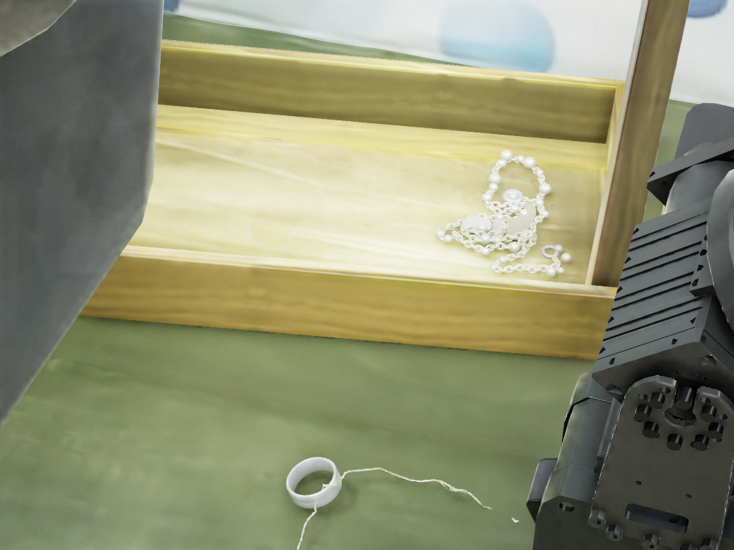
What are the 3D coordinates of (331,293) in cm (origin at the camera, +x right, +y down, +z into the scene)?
(-1.5, 0.8, 112.7)

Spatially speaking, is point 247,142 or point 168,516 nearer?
point 168,516

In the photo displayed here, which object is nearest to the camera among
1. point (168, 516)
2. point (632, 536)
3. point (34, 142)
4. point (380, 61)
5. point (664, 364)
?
point (34, 142)

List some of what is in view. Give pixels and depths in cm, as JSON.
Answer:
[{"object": "silver ring pendant", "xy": [315, 462], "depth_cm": 107.8}]

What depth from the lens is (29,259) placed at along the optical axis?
52.2 centimetres

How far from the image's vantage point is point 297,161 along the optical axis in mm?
1224

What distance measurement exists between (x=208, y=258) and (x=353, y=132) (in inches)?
5.94

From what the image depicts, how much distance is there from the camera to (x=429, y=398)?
1124 millimetres

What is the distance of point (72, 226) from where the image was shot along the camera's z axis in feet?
1.781

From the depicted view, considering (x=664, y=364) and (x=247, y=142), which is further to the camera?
(x=247, y=142)

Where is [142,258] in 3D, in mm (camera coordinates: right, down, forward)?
(-97, -7, 1117)

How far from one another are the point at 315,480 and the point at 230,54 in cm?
23.9

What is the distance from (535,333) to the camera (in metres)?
1.138

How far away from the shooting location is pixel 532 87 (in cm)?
122.9

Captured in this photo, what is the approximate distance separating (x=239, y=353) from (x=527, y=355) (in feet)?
0.418

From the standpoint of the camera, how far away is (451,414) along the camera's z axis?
1.118 metres

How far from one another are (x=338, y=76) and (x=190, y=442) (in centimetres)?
22.2

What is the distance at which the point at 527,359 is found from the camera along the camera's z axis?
3.760 feet
